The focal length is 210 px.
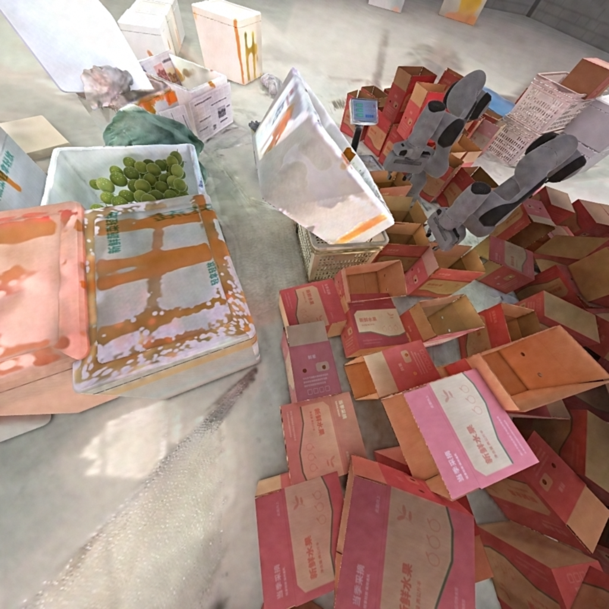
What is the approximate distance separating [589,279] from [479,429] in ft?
4.104

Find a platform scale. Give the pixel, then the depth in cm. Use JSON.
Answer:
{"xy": [360, 109], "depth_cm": 156.6}

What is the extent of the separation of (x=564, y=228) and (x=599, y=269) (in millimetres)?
735

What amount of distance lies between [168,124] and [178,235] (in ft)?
3.615

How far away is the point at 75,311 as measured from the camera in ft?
1.820

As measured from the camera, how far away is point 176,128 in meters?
1.293

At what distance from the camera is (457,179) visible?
1583 millimetres

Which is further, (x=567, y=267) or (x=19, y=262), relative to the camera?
(x=567, y=267)

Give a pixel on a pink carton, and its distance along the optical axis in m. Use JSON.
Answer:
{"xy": [474, 452], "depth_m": 0.550}

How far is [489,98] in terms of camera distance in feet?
3.247

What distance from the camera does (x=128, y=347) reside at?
1.809 feet

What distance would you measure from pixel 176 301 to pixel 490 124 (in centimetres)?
313.6

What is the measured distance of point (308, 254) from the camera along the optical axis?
3.746 feet

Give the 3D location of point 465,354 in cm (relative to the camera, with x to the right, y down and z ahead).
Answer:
(87.0, 26.9, 111.7)

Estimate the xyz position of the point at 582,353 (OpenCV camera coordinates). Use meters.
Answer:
(0.805, 0.142, 0.597)

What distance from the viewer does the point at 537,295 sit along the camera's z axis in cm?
108.1

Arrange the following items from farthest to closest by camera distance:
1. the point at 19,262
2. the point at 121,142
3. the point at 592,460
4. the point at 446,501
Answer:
the point at 121,142
the point at 592,460
the point at 19,262
the point at 446,501

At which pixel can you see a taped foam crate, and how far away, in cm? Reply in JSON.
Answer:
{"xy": [156, 260], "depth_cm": 68.0}

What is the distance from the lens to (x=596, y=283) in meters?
1.066

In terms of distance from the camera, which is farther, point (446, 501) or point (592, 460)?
point (592, 460)
